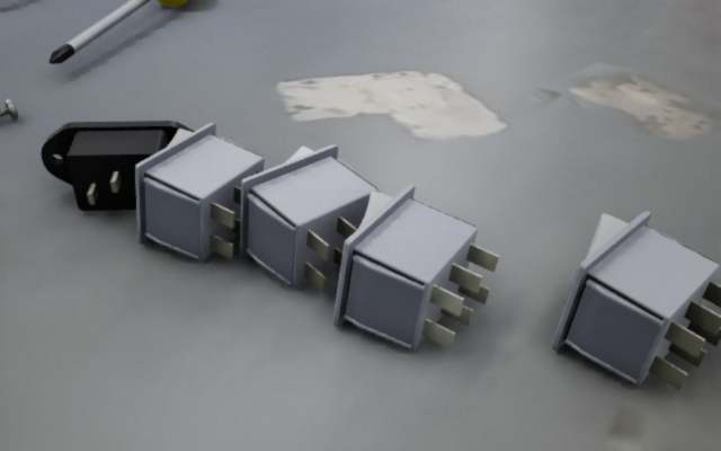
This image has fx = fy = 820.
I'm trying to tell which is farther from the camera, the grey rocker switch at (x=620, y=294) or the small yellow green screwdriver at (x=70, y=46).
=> small yellow green screwdriver
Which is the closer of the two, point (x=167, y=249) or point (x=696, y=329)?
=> point (x=696, y=329)
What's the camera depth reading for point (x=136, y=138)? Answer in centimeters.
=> 23.1
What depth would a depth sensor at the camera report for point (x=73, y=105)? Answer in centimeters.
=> 30.0
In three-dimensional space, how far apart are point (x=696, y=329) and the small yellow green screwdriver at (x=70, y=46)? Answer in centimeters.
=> 25.4
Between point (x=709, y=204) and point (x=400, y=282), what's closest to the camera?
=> point (x=400, y=282)
